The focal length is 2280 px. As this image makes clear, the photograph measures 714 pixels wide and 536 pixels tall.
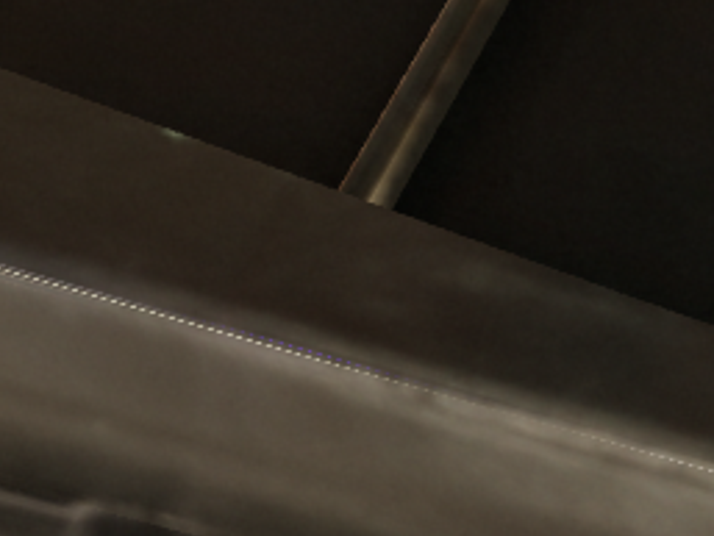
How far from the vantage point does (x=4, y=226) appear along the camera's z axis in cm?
30.5

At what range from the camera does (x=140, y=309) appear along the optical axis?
0.295m

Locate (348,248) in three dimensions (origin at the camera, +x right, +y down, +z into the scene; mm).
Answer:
(-1, -3, 308)

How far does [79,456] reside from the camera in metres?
0.312

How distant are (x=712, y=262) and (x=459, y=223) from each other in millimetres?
44

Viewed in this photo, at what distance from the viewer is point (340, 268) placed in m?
0.304

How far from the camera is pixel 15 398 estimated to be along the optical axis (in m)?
0.310

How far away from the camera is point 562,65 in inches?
17.14

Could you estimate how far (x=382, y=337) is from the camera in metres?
0.294

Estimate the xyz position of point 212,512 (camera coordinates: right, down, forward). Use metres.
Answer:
(-0.019, 0.033, 0.310)

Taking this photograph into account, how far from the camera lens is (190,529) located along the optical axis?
0.313 meters

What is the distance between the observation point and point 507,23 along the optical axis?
44.6cm

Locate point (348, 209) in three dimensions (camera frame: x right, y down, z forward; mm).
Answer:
(-1, -8, 314)
